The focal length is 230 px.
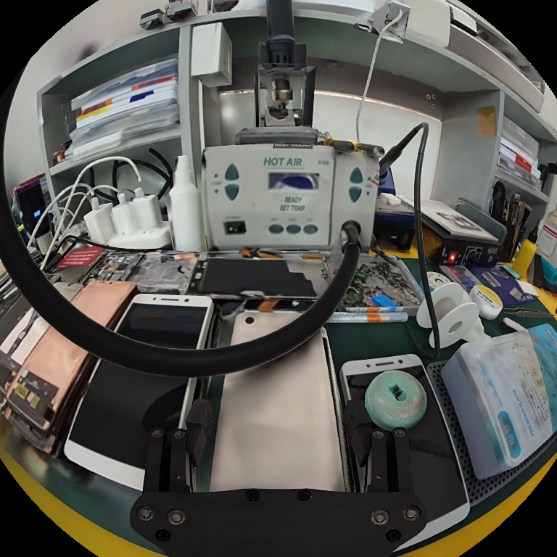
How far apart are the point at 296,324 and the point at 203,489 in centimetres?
12.1

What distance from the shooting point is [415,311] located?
19.2 cm

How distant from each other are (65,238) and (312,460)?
432mm

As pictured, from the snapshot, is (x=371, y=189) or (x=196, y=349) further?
(x=371, y=189)

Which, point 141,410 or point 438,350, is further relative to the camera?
point 438,350

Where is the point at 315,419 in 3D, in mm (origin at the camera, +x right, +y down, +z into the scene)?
(20, 78, 108)

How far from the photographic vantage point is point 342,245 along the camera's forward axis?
232 millimetres

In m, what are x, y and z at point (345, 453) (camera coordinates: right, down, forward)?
(0.037, 0.097, 0.097)

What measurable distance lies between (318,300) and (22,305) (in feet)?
1.140

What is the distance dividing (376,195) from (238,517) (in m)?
0.278

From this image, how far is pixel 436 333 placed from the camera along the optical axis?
12.3 centimetres

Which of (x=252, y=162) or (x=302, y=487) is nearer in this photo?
(x=302, y=487)

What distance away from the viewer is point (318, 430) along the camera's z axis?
0.103 m

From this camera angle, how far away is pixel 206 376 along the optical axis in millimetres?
113

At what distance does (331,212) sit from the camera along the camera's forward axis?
0.786 feet

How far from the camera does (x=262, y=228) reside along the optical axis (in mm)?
248

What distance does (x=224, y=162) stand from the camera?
0.696 feet

